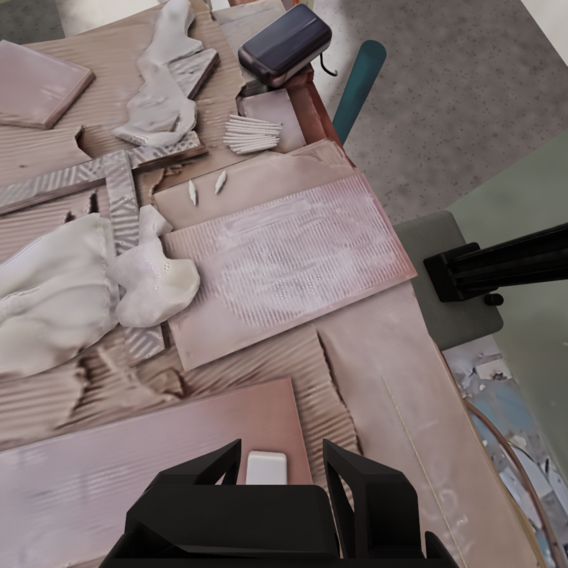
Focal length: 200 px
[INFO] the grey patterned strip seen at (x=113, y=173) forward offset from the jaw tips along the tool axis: 85 millimetres
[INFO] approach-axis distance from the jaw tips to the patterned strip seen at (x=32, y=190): 87 millimetres
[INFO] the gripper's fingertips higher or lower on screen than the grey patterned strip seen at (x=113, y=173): Lower
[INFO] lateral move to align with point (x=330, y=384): 56 millimetres to the right
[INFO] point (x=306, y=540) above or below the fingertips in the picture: Below
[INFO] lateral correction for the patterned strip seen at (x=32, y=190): Left
